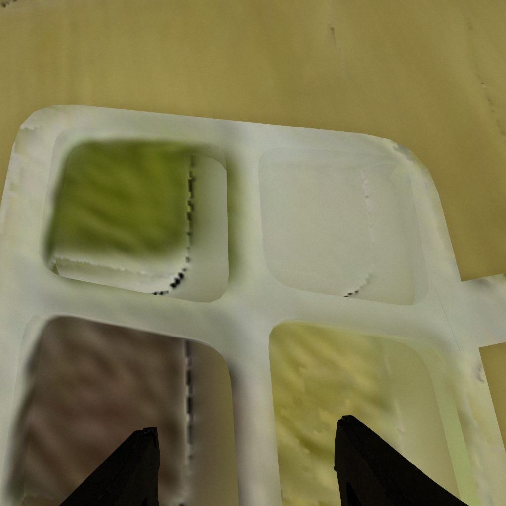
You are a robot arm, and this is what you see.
Prompt: up or down in the picture so the gripper points at point [78, 262]
Response: Up, in the image.

Prompt: up or down in the picture so the gripper points at point [399, 169]
Response: Up, in the image.

Prompt: Can you confirm point [12, 392] lies to the right of the end effector? Return a boolean.
Response: False

Prompt: Is the gripper more to the left than point [78, 262] is? Return a boolean.
Response: False

Prompt: Suppose you drive the end effector forward by 6.2 centimetres. Would you still come up short of point [399, 169]? Return a boolean.
Response: True

Prompt: am i left of point [399, 169]
Return a boolean.
Response: True

Prompt: What is the depth value of point [12, 392]?
Response: Roughly 11.9 centimetres from the viewpoint.

